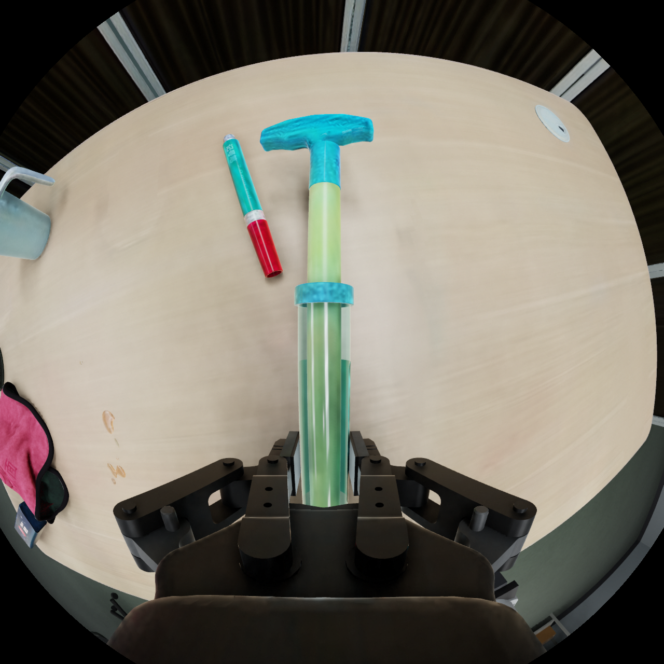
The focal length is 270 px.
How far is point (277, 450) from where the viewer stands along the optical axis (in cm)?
12.3

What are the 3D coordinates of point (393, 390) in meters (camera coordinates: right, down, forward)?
(0.048, 0.046, 0.200)

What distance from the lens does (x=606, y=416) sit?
213 mm

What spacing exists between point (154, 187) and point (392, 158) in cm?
22.9

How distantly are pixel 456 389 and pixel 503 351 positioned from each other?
0.192ft

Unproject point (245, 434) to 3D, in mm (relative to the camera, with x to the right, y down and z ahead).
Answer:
(-70, 83, 195)

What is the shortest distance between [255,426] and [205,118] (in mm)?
310

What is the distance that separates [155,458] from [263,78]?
1.369 feet

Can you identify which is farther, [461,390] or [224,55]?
[224,55]

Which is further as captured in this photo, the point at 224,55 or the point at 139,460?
the point at 224,55

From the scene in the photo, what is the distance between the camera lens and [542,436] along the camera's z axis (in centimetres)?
20.7

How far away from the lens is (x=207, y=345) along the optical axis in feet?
0.64

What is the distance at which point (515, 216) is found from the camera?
207mm

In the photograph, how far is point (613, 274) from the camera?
21.5cm

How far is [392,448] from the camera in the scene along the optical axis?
0.20m

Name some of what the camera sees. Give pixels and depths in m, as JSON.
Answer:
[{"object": "light blue mug", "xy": [44, 242], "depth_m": 0.178}, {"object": "pale blue disc", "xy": [556, 130], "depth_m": 0.212}]

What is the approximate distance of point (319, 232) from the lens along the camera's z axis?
0.419ft
